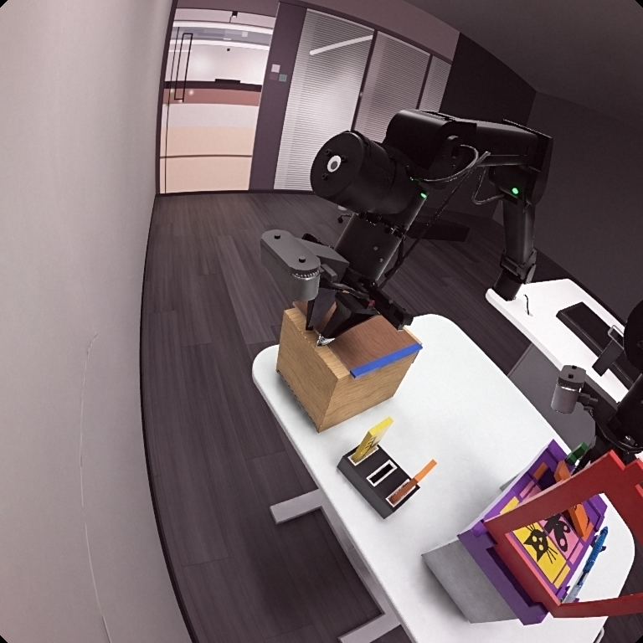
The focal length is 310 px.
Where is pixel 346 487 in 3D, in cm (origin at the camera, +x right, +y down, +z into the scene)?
(3.0, 20.5, 34.3)

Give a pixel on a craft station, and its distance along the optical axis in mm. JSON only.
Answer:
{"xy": [475, 576], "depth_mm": 207}

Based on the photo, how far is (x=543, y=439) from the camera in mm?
443

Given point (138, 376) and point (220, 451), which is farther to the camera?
point (138, 376)

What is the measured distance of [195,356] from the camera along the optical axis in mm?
1293

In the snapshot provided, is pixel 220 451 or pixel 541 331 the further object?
pixel 220 451

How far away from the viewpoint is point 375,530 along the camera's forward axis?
0.303 m

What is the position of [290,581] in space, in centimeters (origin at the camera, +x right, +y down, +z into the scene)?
(-9.2, 76.4, 68.3)

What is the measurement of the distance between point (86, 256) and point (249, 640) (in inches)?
42.21

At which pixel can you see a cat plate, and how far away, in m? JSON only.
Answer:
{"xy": [546, 563], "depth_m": 0.175}

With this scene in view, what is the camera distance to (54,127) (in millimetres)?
292

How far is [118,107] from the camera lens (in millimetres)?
699

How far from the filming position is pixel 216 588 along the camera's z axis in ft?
2.023

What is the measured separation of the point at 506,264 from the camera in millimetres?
610

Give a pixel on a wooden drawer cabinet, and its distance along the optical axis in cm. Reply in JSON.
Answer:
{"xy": [321, 404], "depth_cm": 37.2}

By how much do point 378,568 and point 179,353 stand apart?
1.242 meters

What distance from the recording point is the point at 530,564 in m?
0.152

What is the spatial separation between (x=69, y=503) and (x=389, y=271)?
513mm

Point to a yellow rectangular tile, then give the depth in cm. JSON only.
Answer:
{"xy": [372, 437], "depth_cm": 30.4}

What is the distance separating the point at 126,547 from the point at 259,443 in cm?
66.3

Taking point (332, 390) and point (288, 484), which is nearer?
point (332, 390)
